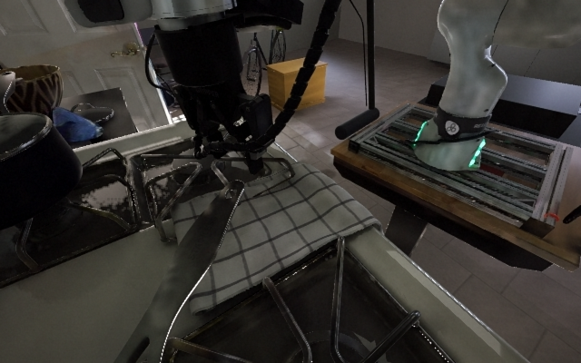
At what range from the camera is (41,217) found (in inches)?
13.27

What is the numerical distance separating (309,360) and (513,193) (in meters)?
0.67

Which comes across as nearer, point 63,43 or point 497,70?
point 497,70

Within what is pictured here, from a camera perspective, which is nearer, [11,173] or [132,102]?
[11,173]

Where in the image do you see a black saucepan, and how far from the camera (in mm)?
(44, 179), 293 mm

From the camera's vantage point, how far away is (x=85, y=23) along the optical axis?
185 millimetres

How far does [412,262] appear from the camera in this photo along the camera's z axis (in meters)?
0.27

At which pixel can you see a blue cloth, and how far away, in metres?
[78,132], 0.836 metres

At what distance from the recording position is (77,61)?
1315 millimetres

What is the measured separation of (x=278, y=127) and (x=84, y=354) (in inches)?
11.09

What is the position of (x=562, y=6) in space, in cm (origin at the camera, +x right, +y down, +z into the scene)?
(43.1, -27.7, 37.0)

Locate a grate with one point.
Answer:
[163,236]

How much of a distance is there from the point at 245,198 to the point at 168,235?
0.12 meters

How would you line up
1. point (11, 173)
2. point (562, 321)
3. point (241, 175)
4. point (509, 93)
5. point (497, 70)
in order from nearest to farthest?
point (11, 173), point (241, 175), point (497, 70), point (509, 93), point (562, 321)

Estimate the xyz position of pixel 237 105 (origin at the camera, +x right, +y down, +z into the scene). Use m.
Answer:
(-0.056, -0.080, 0.245)

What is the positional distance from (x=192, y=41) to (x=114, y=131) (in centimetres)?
92.3

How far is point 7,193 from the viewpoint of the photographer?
266 millimetres

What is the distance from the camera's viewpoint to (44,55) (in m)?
1.27

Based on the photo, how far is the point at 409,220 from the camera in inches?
28.42

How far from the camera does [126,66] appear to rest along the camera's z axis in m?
1.38

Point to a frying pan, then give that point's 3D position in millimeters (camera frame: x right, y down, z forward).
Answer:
(200,246), at (-70, 51, 182)
